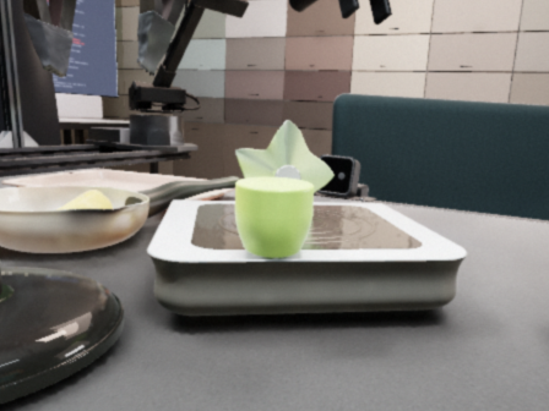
<question>What's the z-distance of the white toy cooker seen at (210, 264) from the camera, in centimeters? Leave out the unit.</question>
<answer>19.8</answer>
<question>Is the spot at (374, 196) in front of the white pan seen at (60, 229), as seen from the camera? (yes/no)</question>
<answer>No.</answer>
<question>Report the depth value at the spot at (27, 61). Give it in centimeters. Leave out the unit.</question>
<answer>87.8</answer>
<question>Need depth of the spot at (306, 352) from the camera. Give it in centimeters. Leave out the unit.</question>
<answer>19.3</answer>
<question>Let me know how far beyond the spot at (181, 188) the spot at (166, 111) sits along the viewing direction. Give it in centimeters. Leave out the unit.</question>
<answer>53.6</answer>
<question>Give the 3D distance separating the spot at (273, 332) and the white pan seen at (60, 229). Give it in centimeters. Leave out the unit.</question>
<answer>15.5</answer>
